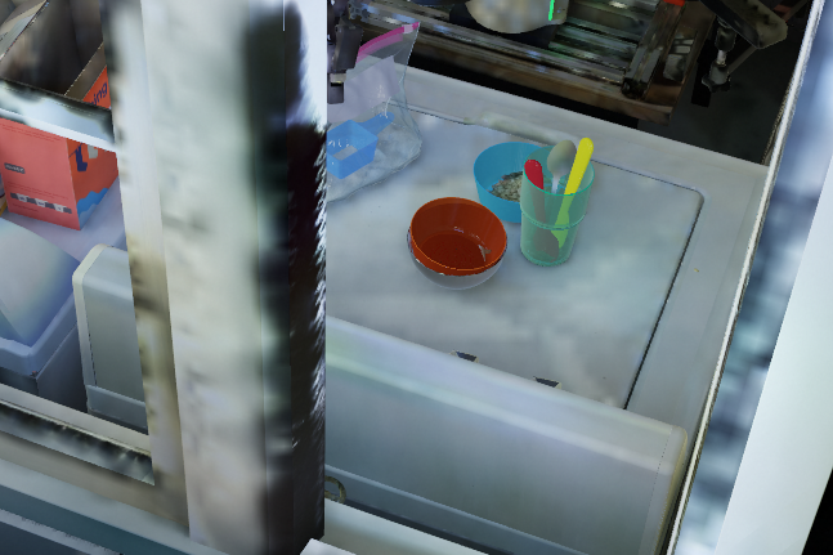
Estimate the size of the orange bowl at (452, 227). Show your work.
True size ~ 11.6 cm
Edges: (410, 236), (505, 236)
Size in the image = 505 - 410 = 95 px
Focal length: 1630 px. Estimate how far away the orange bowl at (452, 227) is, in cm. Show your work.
Depth = focal length * true size / size in the image = 1630 * 11.6 / 95 = 199.0 cm
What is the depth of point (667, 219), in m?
2.122
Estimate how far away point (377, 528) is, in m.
1.548
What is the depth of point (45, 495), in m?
1.559
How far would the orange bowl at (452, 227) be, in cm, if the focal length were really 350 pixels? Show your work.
Depth = focal length * true size / size in the image = 350 * 11.6 / 95 = 42.7 cm
